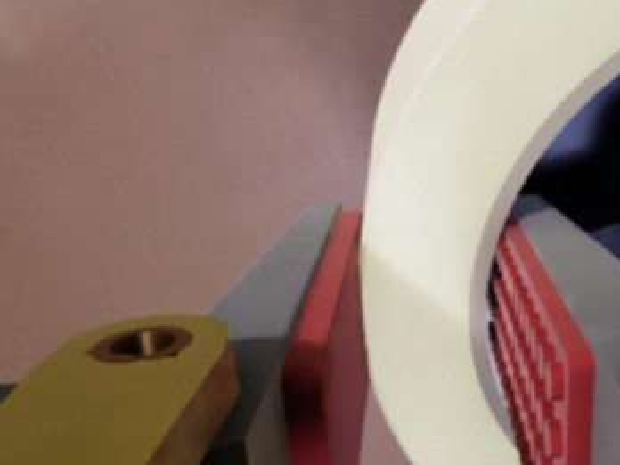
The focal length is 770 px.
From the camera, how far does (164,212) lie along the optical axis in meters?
0.214

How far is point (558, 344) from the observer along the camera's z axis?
0.058 m

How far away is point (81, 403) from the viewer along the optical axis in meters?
0.041

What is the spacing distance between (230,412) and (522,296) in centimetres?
3.7

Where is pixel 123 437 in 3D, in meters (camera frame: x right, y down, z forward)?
(-0.009, 0.010, 0.037)

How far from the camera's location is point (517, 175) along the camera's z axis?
9.0 centimetres

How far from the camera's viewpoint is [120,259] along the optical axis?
0.222 metres

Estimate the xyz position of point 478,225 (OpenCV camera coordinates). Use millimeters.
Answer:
(21, -1, 93)

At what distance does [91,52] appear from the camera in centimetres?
20.3

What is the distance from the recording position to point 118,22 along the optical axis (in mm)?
199

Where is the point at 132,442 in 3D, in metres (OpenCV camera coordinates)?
(-0.008, 0.010, 0.036)

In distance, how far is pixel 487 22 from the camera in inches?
3.31

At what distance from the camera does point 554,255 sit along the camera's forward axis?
0.252 ft
